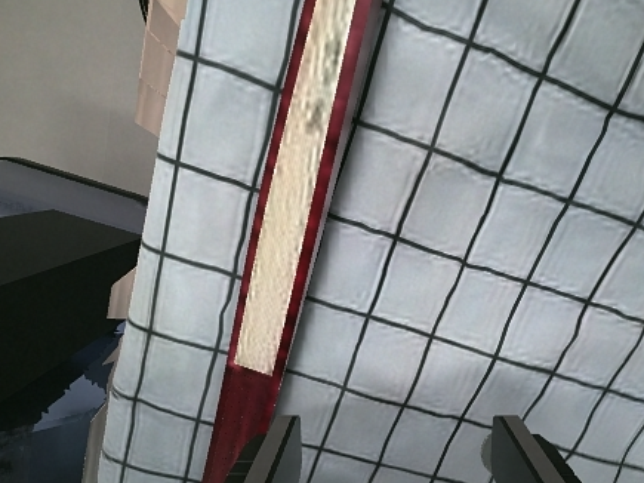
How far from the spot at pixel (x=401, y=262) is the spot at pixel (x=470, y=390), in inches? Roughly is fine. Format: JSON
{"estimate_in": 4}
How far from the spot at pixel (x=578, y=294) is the spot at pixel (x=542, y=280), in inches? Roughly is fine. Format: JSON
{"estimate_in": 1}
How far from the spot at pixel (x=341, y=437) is the spot at pixel (x=218, y=326), in inches? Roughly is fine. Format: JSON
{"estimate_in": 4}
Camera-to-spot at pixel (x=578, y=294) range, in inches? Roughly is fine. Format: JSON
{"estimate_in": 6}
The spot at pixel (x=218, y=326) is how far from the camera, in inches? Roughly is fine. Format: JSON
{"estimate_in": 8}
How far away does the spot at pixel (x=470, y=67) sit from the point where this was shot, in inches? Roughly is fine. Format: JSON
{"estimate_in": 5}
